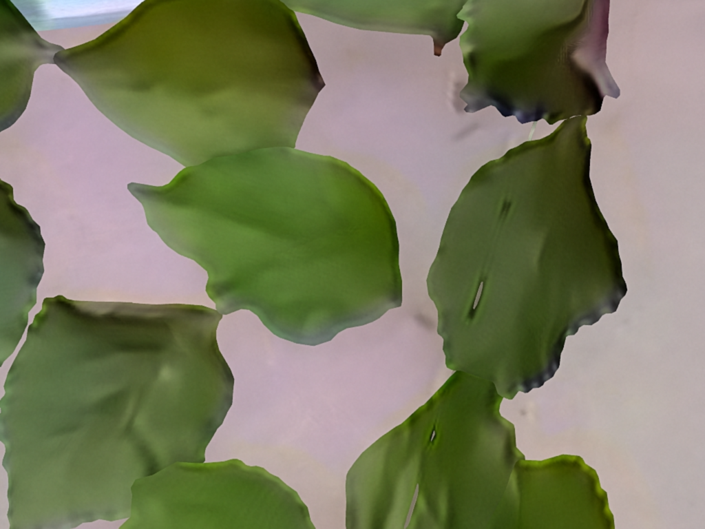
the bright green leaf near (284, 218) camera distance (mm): 233
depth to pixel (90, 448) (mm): 207
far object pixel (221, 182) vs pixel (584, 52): pixel (221, 182)
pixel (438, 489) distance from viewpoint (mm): 209
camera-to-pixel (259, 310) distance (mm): 220
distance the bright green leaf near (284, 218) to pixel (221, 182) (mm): 23
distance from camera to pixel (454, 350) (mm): 219
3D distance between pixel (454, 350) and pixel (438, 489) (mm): 39
